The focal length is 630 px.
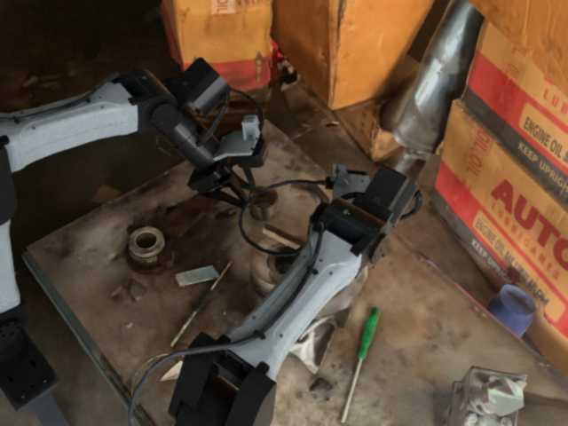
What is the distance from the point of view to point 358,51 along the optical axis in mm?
1629

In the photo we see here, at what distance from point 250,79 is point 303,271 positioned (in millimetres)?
1463

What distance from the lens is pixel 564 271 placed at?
4.643 feet

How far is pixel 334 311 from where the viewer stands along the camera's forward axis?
1150mm

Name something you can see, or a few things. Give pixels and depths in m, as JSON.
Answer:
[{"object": "green handled screwdriver", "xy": [365, 345], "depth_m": 1.109}, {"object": "pale grey rectangular slab", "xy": [201, 277], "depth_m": 1.189}]

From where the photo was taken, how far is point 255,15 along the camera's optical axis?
1.841 metres

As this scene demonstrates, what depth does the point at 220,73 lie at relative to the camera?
6.518 feet

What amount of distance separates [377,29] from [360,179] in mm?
824

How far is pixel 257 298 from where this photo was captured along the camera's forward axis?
3.552 ft

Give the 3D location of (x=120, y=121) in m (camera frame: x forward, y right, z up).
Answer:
(0.838, -0.219, 0.123)

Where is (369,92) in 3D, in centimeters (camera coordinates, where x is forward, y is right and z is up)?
(174.7, 23.9, 33.5)

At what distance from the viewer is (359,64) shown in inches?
65.49

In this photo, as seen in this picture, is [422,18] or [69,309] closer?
[69,309]

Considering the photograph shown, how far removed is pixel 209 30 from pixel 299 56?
0.289 metres

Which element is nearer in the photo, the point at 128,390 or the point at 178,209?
the point at 128,390

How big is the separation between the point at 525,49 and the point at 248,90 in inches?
42.91

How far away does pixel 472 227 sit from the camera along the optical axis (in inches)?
67.31

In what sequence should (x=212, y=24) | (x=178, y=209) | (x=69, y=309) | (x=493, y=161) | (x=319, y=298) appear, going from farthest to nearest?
(x=212, y=24) > (x=493, y=161) > (x=178, y=209) > (x=69, y=309) > (x=319, y=298)
